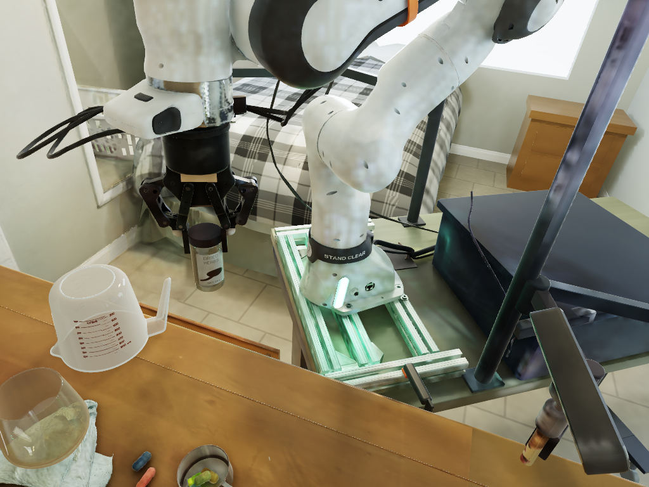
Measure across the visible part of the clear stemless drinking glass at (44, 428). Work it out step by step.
Actual span ≈ 11.0 cm
Edge pixels: (44, 367), (44, 467)
Span in pixels = 467 - 367 = 100 px
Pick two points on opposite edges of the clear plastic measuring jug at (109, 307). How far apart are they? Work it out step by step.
Actual span ≈ 15.8 cm
Edge pixels: (109, 265), (109, 369)
Span in pixels = 369 - 265 = 104 px
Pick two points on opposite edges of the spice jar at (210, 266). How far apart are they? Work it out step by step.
Actual span ≈ 4.0 cm
Edge pixels: (192, 268), (223, 265)
Span in pixels = sqrt((223 - 192)^2 + (268 - 265)^2) = 31 px
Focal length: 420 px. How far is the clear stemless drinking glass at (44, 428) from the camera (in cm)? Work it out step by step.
Depth = focal length * actual span / span in pixels = 420 * 11.0 / 100 = 46.2 cm
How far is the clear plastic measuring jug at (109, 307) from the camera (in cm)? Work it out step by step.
Depth = focal length * actual span / span in pixels = 420 * 15.8 / 104 = 63.8 cm
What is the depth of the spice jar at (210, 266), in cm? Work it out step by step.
Depth = focal length * actual span / span in pixels = 420 * 4.0 / 31 = 54.2 cm
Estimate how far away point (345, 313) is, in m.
0.851
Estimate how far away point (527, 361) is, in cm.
76.4
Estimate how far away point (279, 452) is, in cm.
55.9
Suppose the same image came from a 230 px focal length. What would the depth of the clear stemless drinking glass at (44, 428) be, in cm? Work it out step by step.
Depth = focal length * actual span / span in pixels = 230 * 11.0 / 100 = 25.3 cm
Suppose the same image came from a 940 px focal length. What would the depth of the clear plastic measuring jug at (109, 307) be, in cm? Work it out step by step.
Depth = focal length * actual span / span in pixels = 940 * 15.8 / 104 = 142.8 cm
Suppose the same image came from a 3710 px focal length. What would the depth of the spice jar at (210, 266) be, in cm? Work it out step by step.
Depth = focal length * actual span / span in pixels = 3710 * 4.0 / 31 = 478.7 cm
